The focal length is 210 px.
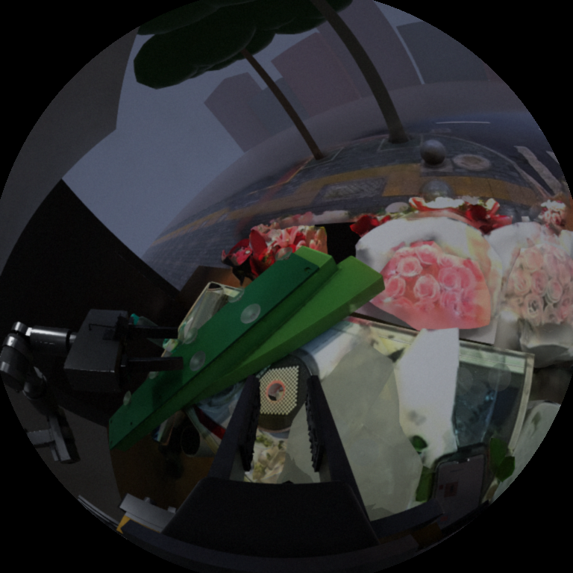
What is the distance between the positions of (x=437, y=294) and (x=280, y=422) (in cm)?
43.7

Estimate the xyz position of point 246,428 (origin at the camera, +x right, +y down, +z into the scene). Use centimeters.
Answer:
(-1.6, 5.8, 6.9)

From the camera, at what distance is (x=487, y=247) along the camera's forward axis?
354mm

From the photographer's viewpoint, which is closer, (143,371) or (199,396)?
(143,371)

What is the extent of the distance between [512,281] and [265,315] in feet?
2.044

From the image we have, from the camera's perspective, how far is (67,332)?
18.7 centimetres

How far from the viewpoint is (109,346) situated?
21.5cm

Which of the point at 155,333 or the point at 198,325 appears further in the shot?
the point at 198,325

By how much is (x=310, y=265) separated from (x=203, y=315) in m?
0.393

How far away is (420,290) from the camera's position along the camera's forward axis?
1.438 feet

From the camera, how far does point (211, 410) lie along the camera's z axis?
1.257ft

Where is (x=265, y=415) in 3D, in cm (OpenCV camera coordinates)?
(-3.6, 22.7, 31.2)

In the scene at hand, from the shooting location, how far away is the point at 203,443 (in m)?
0.723

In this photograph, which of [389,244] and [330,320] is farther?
[389,244]

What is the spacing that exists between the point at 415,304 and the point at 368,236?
271 millimetres

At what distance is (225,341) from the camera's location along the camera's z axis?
358mm

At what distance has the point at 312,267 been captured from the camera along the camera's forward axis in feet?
1.286
